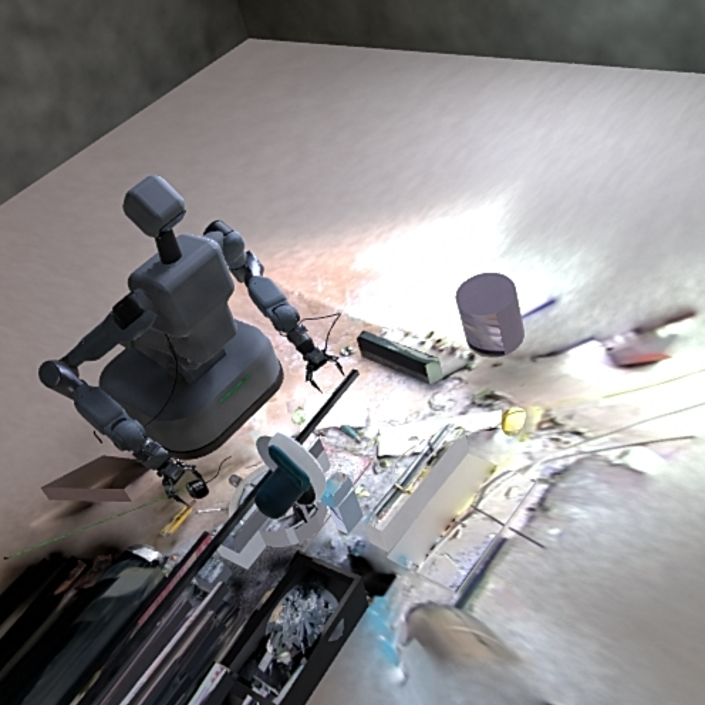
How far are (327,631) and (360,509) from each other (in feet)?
1.731

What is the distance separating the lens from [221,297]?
2.846 meters

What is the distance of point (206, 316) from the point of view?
9.264 ft

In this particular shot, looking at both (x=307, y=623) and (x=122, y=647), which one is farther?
(x=122, y=647)

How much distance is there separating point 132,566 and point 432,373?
4.175 ft

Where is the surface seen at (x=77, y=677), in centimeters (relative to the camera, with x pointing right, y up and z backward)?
(-83.2, -98.2, -250.6)

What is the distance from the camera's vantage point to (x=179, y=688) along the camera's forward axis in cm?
238.7

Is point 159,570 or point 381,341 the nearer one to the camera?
point 159,570

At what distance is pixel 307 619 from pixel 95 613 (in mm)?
720

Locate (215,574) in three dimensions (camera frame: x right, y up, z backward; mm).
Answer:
(-439, -711, -2666)

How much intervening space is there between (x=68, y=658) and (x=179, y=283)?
120.4 centimetres

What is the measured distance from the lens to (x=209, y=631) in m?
2.503

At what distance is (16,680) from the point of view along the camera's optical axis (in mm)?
2503

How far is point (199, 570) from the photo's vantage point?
2.649 metres

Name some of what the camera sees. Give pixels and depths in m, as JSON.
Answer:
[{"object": "black scrap bin", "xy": [317, 603], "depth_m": 2.424}, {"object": "miter saw", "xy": [296, 489], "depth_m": 2.459}, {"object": "flat brownish-grey block", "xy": [114, 471], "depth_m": 3.111}]

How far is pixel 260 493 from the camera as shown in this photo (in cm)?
243.3

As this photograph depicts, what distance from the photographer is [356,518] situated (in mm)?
2755
